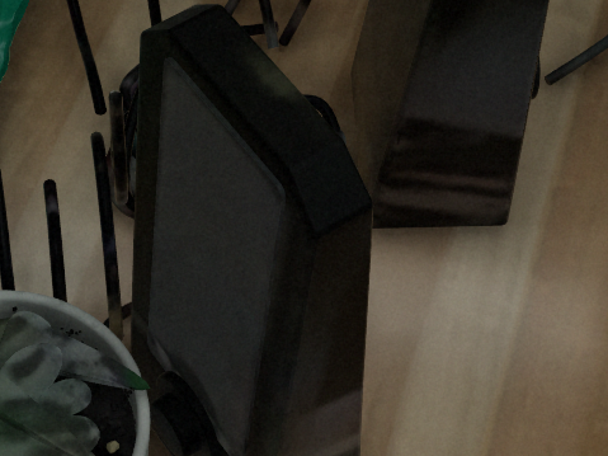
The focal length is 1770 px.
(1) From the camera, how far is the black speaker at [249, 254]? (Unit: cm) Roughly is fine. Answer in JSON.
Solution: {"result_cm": 39}
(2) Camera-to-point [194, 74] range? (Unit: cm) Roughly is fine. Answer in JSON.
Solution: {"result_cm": 38}
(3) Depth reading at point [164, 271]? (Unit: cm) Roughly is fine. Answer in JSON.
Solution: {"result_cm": 44}
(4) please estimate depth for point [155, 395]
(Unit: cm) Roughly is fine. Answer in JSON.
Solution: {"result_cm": 50}
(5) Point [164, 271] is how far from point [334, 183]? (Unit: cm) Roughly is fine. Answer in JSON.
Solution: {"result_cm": 9}
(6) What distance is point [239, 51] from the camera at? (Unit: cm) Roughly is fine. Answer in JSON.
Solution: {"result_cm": 38}
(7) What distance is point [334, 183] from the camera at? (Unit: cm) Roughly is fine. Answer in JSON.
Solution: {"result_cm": 37}
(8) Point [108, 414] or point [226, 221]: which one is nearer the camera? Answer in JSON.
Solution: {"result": "point [226, 221]"}
